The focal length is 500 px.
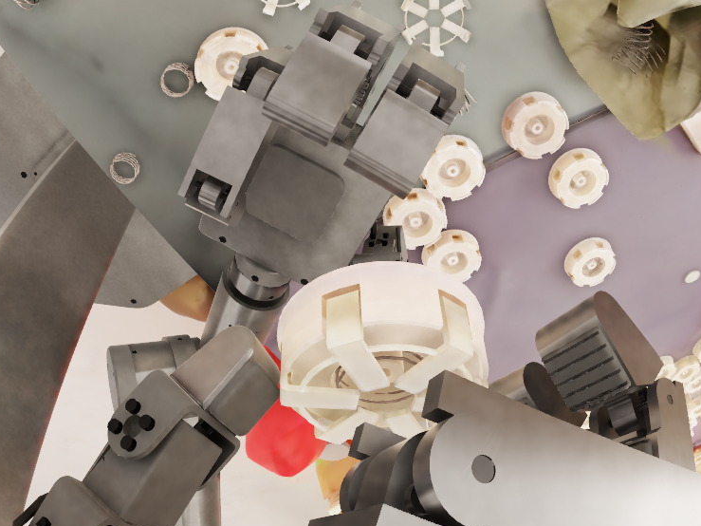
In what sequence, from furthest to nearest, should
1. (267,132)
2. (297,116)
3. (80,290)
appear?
(80,290), (267,132), (297,116)

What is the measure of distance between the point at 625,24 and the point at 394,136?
0.877 ft

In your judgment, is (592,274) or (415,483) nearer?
(415,483)

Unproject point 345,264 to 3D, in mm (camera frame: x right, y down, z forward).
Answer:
(-3, 1, 300)

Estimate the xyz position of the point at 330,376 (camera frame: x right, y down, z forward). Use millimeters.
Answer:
(-6, 32, 140)

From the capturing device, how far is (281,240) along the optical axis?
0.301 metres

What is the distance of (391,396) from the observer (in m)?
0.157

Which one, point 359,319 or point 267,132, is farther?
point 267,132

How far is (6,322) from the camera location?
1.349 feet

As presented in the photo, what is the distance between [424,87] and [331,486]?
146.9cm

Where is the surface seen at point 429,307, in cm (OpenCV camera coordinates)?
(2.0, 1.1, 12.6)

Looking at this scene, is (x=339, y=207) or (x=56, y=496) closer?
(x=56, y=496)

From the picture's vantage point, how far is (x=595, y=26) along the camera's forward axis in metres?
0.373

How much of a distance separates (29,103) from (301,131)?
72.8cm

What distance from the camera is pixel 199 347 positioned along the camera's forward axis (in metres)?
0.406

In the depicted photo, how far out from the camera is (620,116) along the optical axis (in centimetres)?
39.2

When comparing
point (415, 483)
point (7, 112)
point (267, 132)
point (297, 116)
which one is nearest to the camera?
point (415, 483)

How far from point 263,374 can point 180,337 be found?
12.06 inches

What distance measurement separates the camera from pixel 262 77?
20.1 cm

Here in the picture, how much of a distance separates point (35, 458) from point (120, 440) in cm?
37.3

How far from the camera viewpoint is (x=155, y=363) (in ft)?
1.236

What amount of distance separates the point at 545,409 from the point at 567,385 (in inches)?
0.53

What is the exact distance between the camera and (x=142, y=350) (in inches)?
15.02
